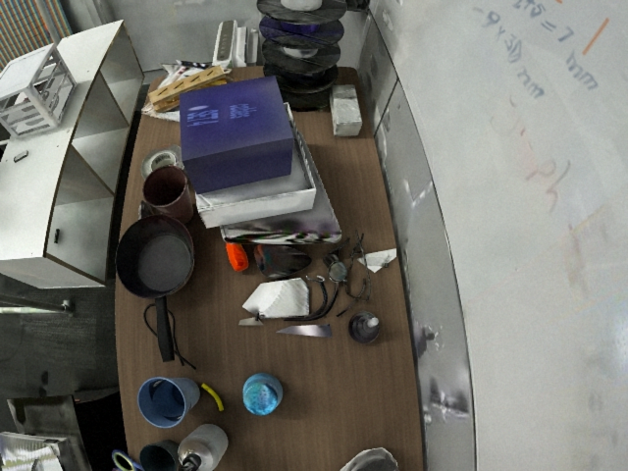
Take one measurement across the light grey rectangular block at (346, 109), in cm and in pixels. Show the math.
Actual size ~ 7.3 cm
Endpoints: (330, 112), (359, 108)
Apparent size = sqrt((359 - 330)**2 + (112 - 108)**2) = 29 px
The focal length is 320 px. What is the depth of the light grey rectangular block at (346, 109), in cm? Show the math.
Distance = focal length * actual size / apparent size = 320 * 7.3 / 29 = 80.6 cm
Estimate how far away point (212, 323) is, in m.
0.591
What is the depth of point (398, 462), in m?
0.519
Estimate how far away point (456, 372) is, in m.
0.456
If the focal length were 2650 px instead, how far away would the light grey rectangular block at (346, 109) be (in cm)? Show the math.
Distance = focal length * actual size / apparent size = 2650 * 7.3 / 29 = 667.1 cm
